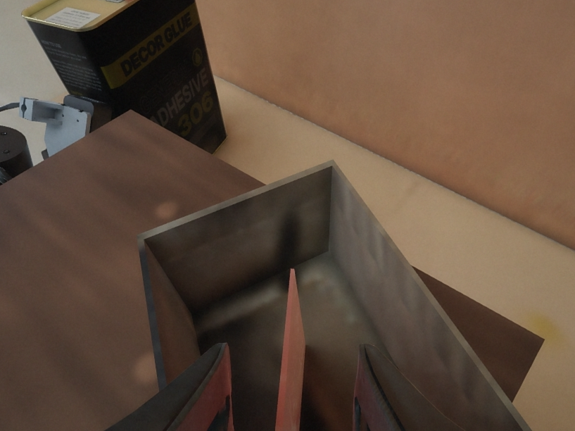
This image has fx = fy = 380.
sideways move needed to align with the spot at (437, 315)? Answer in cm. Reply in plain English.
Looks like 4.6 cm right.

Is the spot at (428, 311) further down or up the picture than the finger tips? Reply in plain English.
In the picture, the spot at (428, 311) appears further up.

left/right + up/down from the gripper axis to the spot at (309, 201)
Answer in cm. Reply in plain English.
Shift 0.6 cm right and 1.4 cm up.

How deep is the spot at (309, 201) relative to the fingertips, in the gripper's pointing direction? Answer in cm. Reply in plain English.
About 8.8 cm, forward only.

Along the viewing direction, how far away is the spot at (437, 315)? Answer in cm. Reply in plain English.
It's roughly 12.3 cm from the lens.

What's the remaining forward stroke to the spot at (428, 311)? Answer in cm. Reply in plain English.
The spot at (428, 311) is 3.1 cm ahead.

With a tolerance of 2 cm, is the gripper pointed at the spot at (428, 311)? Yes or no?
No

